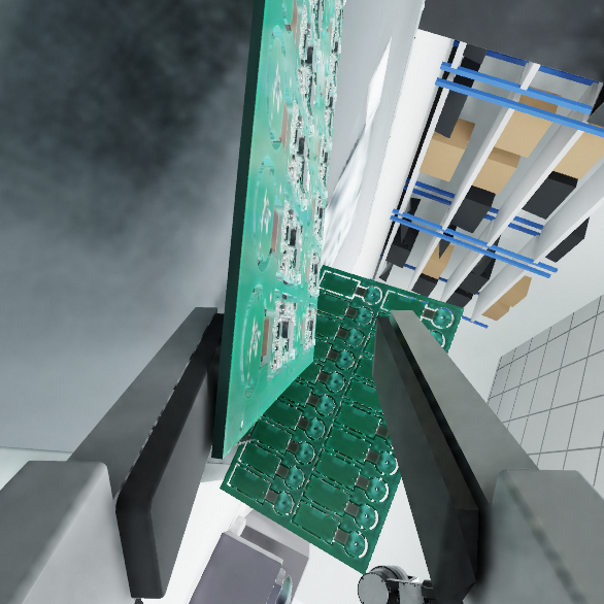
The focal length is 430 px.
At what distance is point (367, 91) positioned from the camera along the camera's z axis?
0.407 meters

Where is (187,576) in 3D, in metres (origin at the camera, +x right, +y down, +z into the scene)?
(-0.424, 1.014, 1.572)

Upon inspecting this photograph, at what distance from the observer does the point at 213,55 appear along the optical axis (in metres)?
0.150

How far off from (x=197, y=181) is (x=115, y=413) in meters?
0.142

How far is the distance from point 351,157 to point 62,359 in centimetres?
37.9

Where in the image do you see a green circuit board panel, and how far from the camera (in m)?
[289, 165], 0.092 m

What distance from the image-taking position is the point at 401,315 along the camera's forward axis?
0.252 feet

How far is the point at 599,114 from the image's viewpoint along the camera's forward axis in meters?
0.609

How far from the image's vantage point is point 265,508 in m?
0.348

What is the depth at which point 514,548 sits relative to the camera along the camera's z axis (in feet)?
0.105

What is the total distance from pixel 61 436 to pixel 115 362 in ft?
0.105

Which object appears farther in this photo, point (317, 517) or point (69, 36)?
point (317, 517)

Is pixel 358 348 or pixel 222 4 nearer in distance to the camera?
pixel 222 4

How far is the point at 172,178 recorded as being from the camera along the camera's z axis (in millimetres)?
156

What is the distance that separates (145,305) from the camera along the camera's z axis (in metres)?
0.174

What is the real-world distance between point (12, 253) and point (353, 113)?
1.132 feet

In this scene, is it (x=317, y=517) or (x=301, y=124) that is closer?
(x=301, y=124)

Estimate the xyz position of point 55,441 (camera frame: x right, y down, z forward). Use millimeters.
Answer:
(-88, 50, 151)
